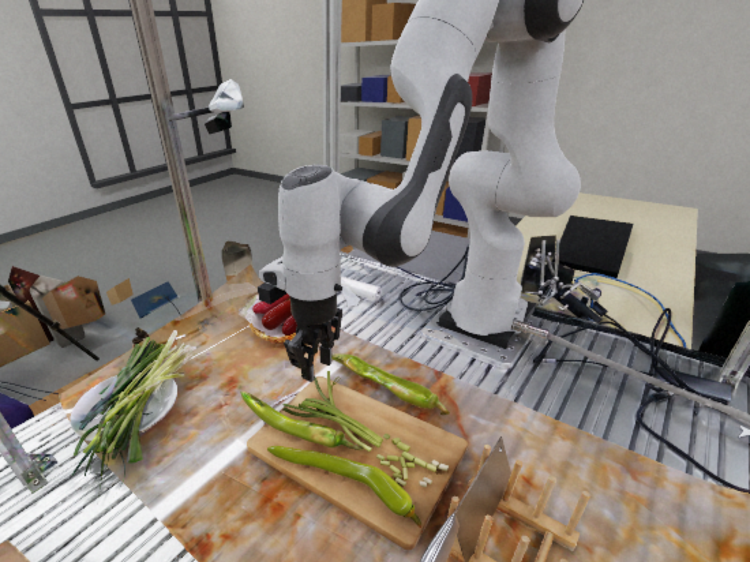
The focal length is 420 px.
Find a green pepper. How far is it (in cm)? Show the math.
Pixel: (323, 437)
Edge pixels: (246, 404), (356, 450)
Span in the image = sqrt((356 - 246)^2 + (450 - 404)^2) = 119 px
Real span ≈ 23.1 cm
Depth = focal length * real span / span in the image = 420 * 23.1 / 119 = 81.5 cm
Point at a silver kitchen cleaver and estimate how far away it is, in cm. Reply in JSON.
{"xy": [458, 521], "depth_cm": 57.0}
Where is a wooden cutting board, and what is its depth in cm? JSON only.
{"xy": [348, 403], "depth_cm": 85.6}
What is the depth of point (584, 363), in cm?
97.1
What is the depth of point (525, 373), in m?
0.935
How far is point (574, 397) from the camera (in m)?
0.866
